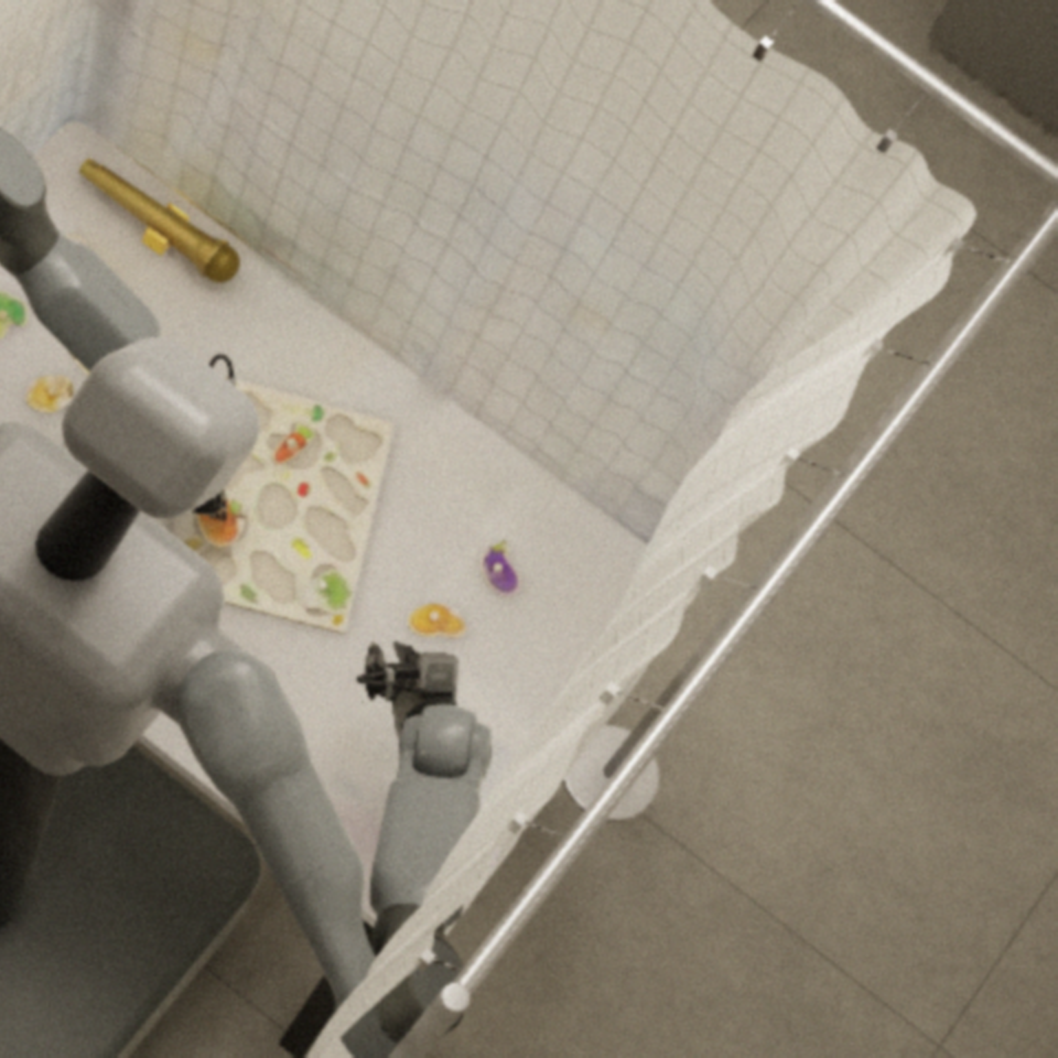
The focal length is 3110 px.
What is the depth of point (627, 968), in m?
4.479
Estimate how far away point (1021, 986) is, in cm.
458.5
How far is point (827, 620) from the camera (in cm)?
476.8
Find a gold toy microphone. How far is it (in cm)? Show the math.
Position in the image: (223, 265)
Endpoints: (104, 165), (233, 275)
Apparent span = √((233 − 104)² + (275 − 165)²) = 170 px
Physical span ≈ 22.2 cm
Distance from the camera = focal length × physical span / apparent span = 3110 × 22.2 / 170 = 406.1 cm
